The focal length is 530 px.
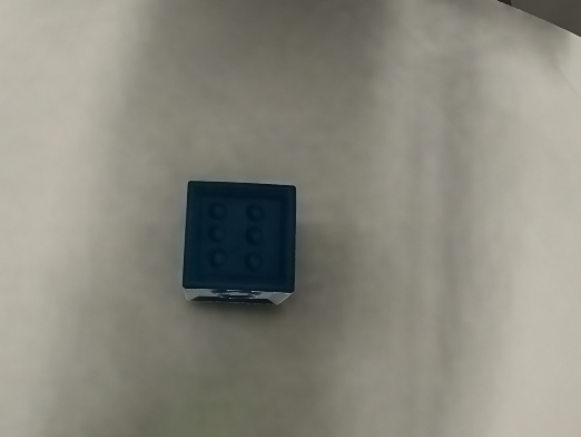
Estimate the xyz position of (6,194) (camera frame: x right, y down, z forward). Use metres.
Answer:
(-0.172, -0.019, 0.290)

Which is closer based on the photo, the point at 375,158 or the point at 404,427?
the point at 404,427

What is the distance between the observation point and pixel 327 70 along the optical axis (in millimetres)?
346

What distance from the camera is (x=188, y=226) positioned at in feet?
0.819

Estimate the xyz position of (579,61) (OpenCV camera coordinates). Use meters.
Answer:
(0.248, -0.137, 0.396)

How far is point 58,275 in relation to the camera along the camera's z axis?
0.284 metres

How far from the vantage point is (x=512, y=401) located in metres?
0.313

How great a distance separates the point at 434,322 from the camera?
12.44 inches

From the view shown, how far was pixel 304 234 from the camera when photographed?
1.033 ft

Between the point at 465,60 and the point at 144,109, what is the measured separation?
23.2 centimetres

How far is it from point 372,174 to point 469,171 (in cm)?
7.1

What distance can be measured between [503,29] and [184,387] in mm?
355

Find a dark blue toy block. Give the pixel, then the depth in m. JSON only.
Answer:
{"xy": [232, 250], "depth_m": 0.253}

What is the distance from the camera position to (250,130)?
0.326m

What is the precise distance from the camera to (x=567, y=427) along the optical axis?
316 millimetres

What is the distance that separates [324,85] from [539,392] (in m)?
0.247
